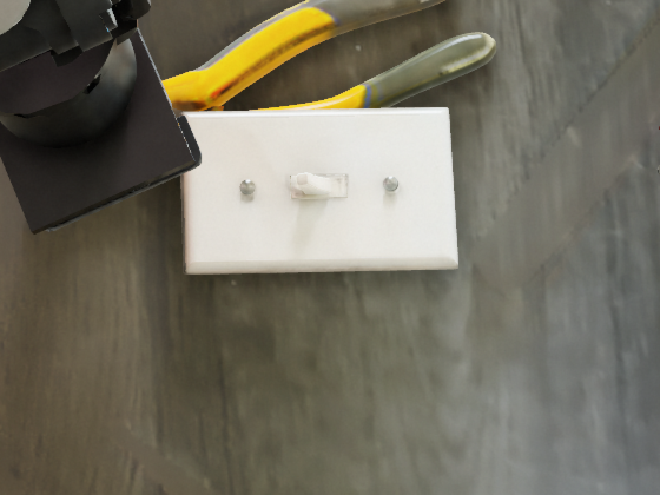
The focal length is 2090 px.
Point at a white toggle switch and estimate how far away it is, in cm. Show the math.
Position in the image: (335, 186)
Opposite edges: (289, 186), (346, 186)
Span in pixels = 346 - 289 = 57 px
Real span ≈ 2.4 cm
Depth = focal length * real span / span in pixels = 2090 * 2.4 / 57 = 88.0 cm
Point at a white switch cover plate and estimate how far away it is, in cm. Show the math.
Position in the image: (238, 218)
Opposite edges: (181, 193), (453, 187)
Span in pixels = sqrt((453 - 181)^2 + (193 - 187)^2) = 272 px
Real span ≈ 11.5 cm
Depth = focal length * real span / span in pixels = 2090 * 11.5 / 272 = 88.4 cm
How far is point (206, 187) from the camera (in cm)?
87.6
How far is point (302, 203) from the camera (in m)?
0.876
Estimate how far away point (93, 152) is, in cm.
76.6
